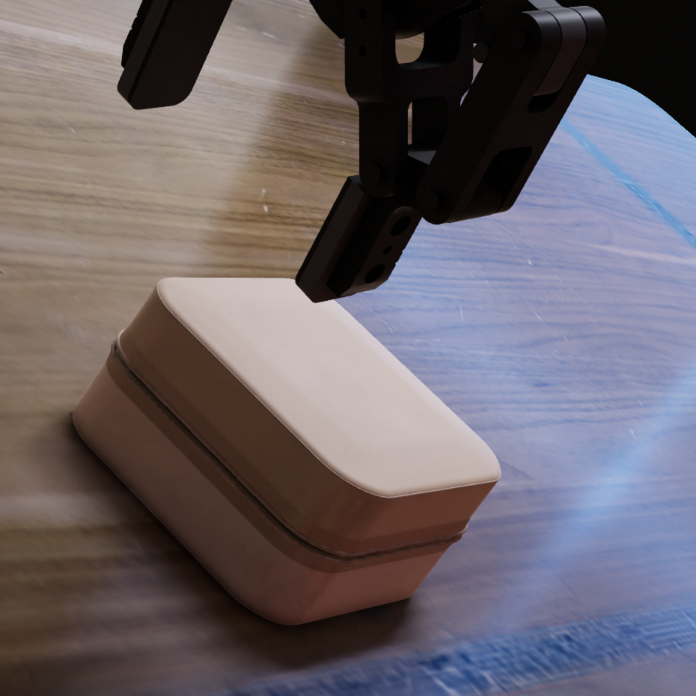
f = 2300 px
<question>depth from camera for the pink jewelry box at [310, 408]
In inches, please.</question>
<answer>25.5</answer>
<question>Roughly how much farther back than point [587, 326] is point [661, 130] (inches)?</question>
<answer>17.8</answer>
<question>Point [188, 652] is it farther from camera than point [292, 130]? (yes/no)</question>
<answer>no</answer>
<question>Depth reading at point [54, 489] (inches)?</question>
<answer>25.2</answer>
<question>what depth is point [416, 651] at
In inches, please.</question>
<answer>27.1</answer>
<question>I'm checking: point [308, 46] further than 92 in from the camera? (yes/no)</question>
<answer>no</answer>
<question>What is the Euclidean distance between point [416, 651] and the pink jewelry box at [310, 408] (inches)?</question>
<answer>3.5</answer>
